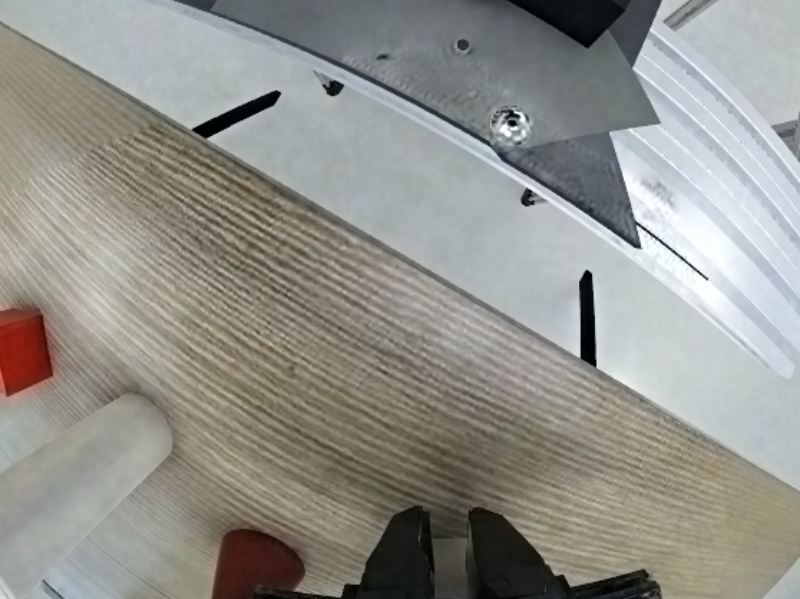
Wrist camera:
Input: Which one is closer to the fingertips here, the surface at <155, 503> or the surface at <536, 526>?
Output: The surface at <536, 526>.
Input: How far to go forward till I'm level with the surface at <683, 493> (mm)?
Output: ~13 mm.
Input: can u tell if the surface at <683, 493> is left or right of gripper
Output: Right.
